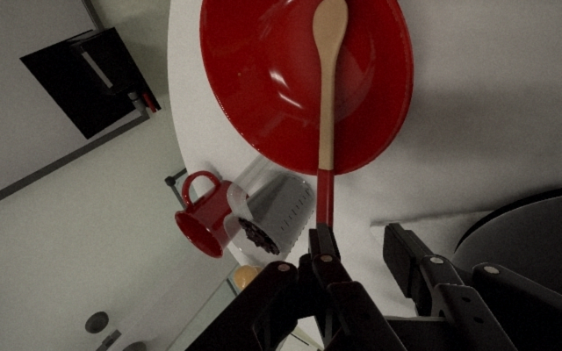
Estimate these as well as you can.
To aim directly at the wooden spoon at 335,10, the end effector must shift, in its own camera frame, up.
In the pointing direction, the distance still to close between the jaws and the clear measuring cup at 280,193 is 5 inches.
The fingertips lie closer to one of the point at 405,122 and the red mug at 196,218: the point at 405,122.
To center the point at 457,14 on the tool axis, the gripper moves 2 inches right and 5 inches up.
From the fingertips, the distance to the point at 217,218 comes to 10 inches.
To center on the clear measuring cup at 280,193, the arm must translate left.
The side of the gripper that the wooden spoon at 335,10 is on is the left.
